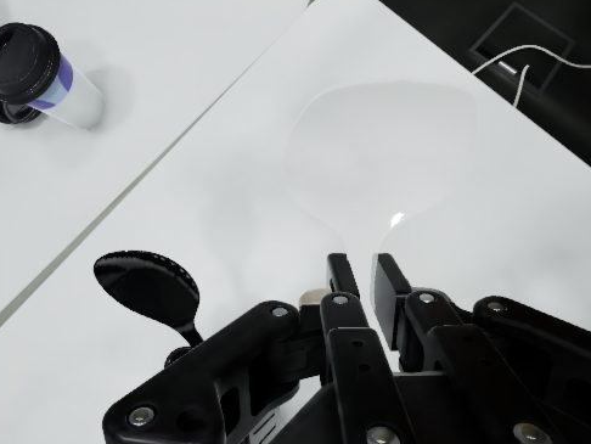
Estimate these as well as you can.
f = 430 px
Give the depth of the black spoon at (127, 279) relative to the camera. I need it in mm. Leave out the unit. 274
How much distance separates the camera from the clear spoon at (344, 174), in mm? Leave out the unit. 151
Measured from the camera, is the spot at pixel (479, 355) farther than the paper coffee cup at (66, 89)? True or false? false
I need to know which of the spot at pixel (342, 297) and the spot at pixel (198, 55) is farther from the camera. spot at pixel (198, 55)
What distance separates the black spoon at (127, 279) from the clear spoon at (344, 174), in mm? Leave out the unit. 183
